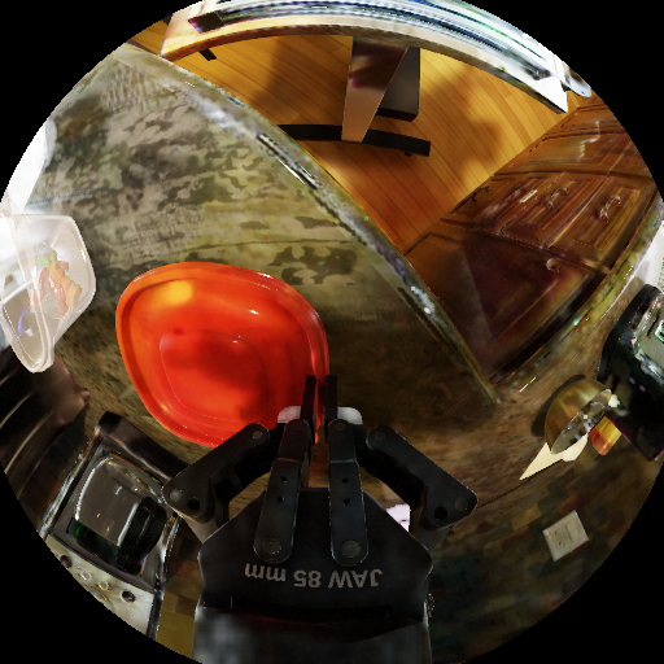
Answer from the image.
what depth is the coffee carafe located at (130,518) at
approximately 18.0 cm
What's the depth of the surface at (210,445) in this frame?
approximately 18.1 cm
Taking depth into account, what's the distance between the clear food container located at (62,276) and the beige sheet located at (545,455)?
approximately 75.4 cm
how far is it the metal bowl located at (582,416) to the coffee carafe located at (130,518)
approximately 67.1 cm
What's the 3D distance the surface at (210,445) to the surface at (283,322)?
approximately 13.9 cm
